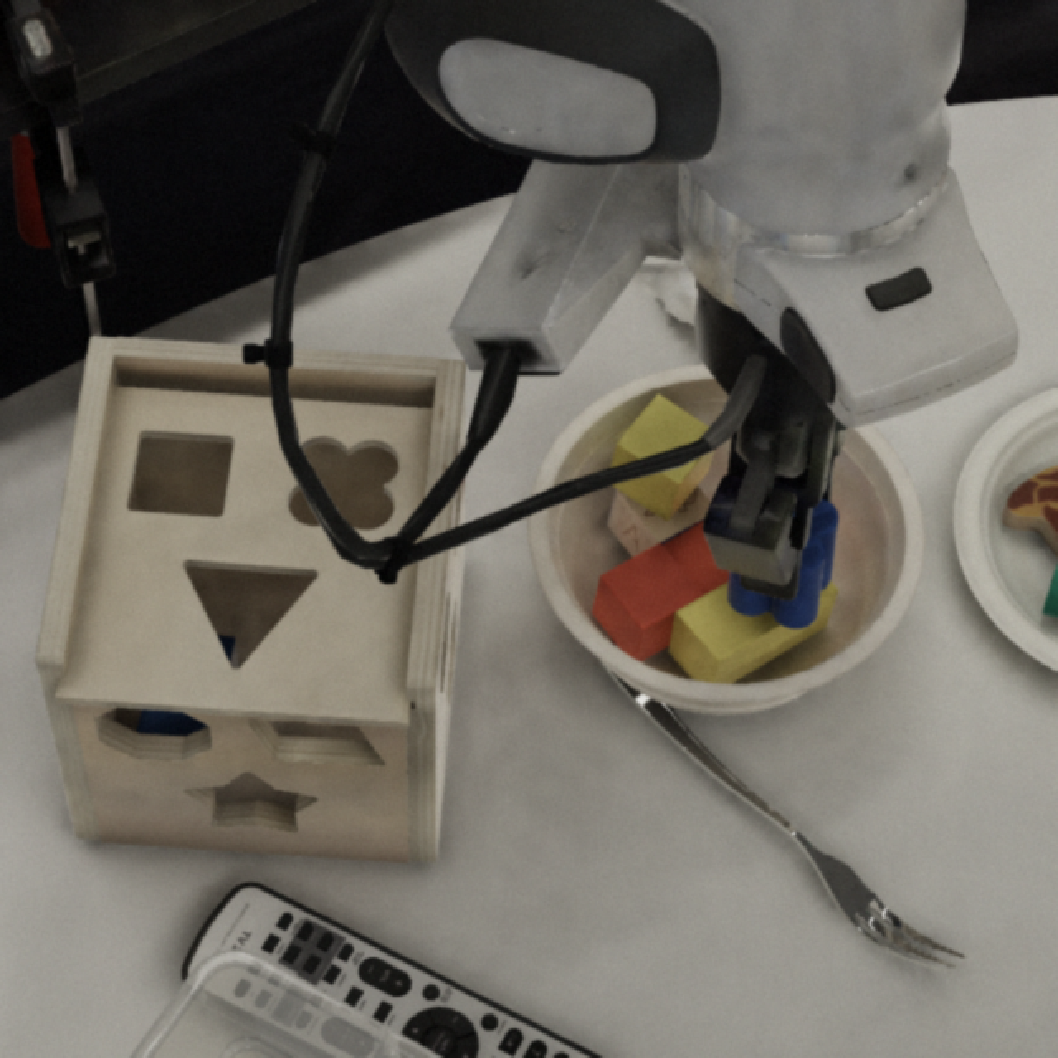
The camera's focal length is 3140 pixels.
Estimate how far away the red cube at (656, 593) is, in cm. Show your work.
True size ≈ 4.2 cm
Edges: (606, 633), (684, 571)
Apparent size = √((684 - 606)² + (633 - 571)²) = 100 px
Distance = focal length × true size / apparent size = 3140 × 4.2 / 100 = 131.9 cm
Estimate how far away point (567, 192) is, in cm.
106.7
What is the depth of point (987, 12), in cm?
242.8
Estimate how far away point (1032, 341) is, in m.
1.347
